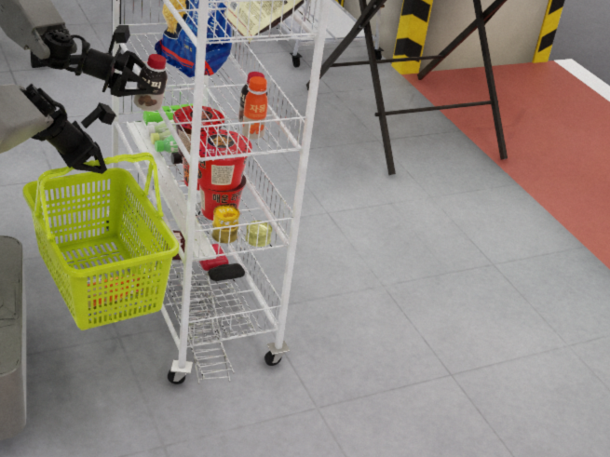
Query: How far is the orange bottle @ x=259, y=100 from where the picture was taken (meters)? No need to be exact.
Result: Roughly 2.1 meters.
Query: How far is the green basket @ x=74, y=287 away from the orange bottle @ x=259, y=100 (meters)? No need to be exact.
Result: Roughly 0.6 meters.
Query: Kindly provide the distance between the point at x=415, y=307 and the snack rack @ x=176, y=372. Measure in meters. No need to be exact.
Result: Roughly 0.8 meters.
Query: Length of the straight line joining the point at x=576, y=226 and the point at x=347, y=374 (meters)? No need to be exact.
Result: Roughly 1.1 meters.
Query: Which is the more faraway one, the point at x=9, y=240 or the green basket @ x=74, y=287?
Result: The point at x=9, y=240.
